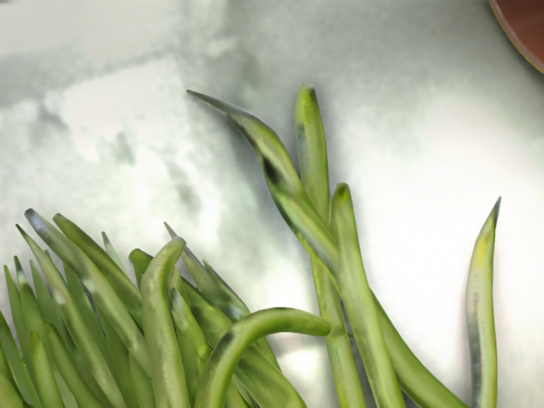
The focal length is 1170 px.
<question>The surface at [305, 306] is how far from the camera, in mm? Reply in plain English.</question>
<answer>About 419 mm.</answer>
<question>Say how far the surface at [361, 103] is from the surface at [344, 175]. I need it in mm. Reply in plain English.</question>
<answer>It's about 29 mm.</answer>
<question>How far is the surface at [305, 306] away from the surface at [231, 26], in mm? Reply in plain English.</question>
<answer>Roughly 111 mm.</answer>
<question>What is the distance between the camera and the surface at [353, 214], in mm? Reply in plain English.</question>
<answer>The camera is 416 mm from the surface at [353, 214].</answer>
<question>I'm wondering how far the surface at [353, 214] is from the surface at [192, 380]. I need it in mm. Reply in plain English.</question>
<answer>Somewhere around 85 mm.</answer>
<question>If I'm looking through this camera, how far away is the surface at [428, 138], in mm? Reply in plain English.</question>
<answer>441 mm, roughly.</answer>
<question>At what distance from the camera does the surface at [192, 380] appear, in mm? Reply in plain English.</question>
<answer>378 mm from the camera.</answer>
